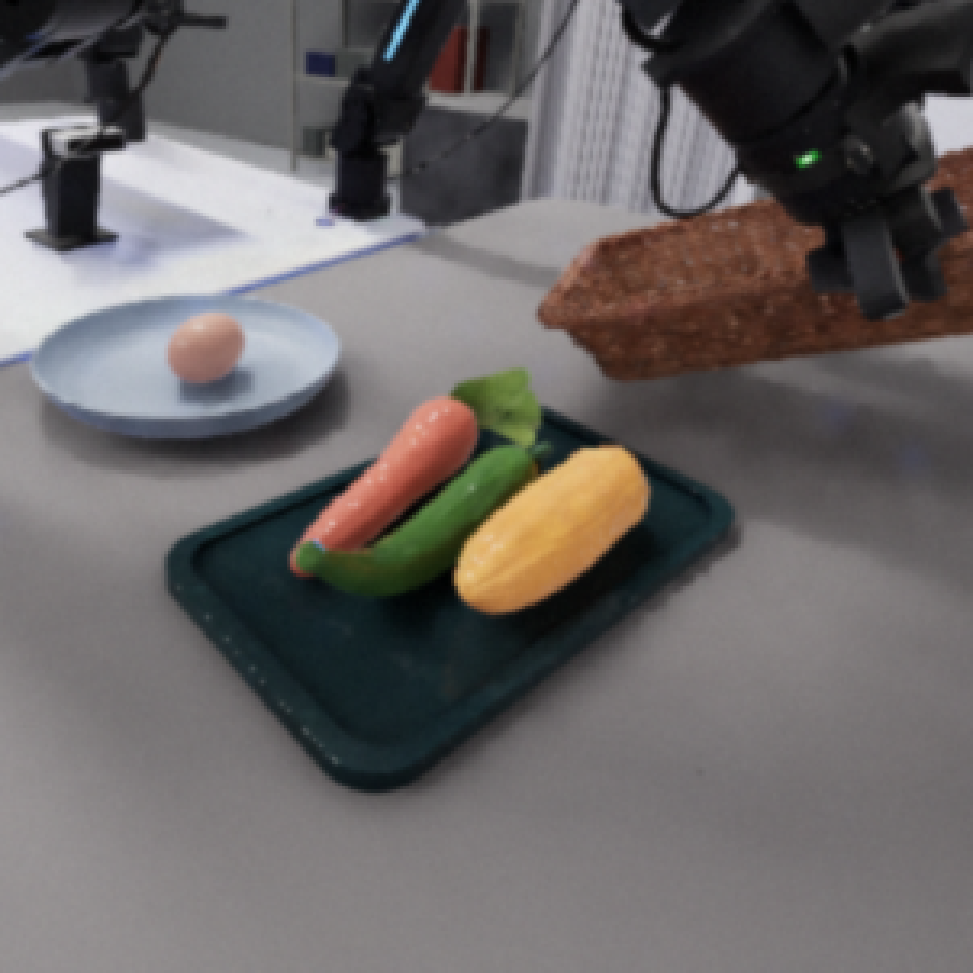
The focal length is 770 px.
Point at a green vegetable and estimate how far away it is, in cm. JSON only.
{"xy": [391, 555], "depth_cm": 33.0}
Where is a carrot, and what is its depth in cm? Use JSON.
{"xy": [436, 452], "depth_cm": 40.3}
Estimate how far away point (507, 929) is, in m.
0.231
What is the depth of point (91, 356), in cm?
54.5
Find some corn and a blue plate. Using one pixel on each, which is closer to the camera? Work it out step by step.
Corn: at (555, 510), depth: about 33.5 cm
Blue plate: at (85, 372), depth: about 52.6 cm
Depths: 33.5 < 52.6
Closer: corn
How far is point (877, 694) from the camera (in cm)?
32.0
